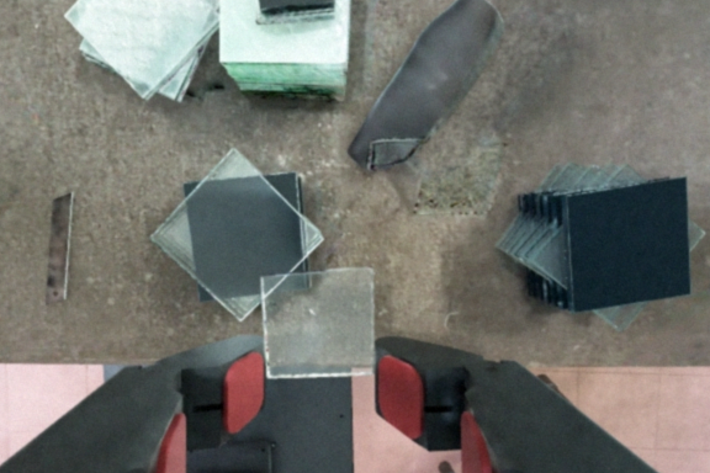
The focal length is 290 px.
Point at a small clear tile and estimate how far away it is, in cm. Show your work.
Location: (329, 343)
Edges: (262, 325), (373, 320)
Size in pixels = √((373 - 262)² + (325 - 320)²) = 111 px
Physical size ≈ 6.4 cm
Depth = focal length · physical size / size in pixels = 290 · 6.4 / 111 = 16.7 cm
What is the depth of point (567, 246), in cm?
20.3
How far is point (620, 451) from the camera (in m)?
0.079
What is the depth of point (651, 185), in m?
0.198
